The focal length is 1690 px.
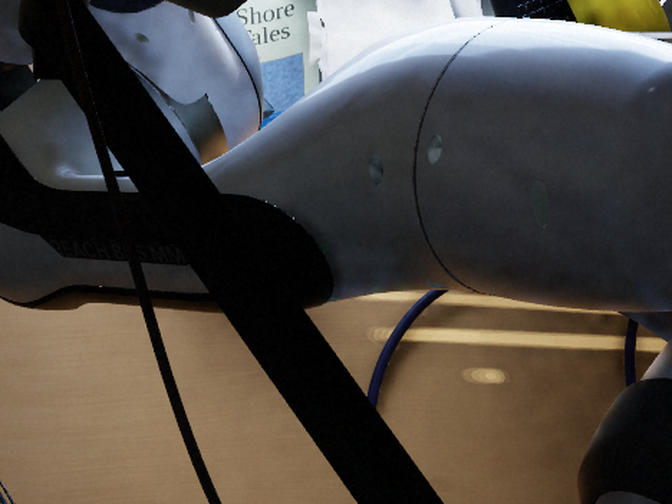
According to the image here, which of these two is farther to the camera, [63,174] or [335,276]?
[63,174]

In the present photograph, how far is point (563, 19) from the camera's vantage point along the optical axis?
3.856 ft

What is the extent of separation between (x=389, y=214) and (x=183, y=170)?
112mm

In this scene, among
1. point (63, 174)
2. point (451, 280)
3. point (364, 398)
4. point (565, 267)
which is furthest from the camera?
point (63, 174)

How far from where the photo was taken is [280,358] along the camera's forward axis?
0.556 metres

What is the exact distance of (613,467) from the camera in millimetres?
571

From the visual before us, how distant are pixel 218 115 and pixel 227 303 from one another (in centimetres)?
28.5

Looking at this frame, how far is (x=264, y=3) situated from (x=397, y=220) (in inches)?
22.25

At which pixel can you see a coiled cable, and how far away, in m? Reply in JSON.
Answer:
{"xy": [397, 338], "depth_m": 1.130}

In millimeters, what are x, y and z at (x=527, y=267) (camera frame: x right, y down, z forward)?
(69, 6, 621)

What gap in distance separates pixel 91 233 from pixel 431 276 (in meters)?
0.162

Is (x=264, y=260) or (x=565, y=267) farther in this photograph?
(x=565, y=267)

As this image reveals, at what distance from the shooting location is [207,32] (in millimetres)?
828

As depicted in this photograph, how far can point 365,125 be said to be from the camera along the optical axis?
2.169 ft

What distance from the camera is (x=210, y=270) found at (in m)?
0.571

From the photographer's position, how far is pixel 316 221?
67.7 cm

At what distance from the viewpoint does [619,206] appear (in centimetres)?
58.2

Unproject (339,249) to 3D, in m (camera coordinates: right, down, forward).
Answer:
(0.001, -0.001, 0.681)
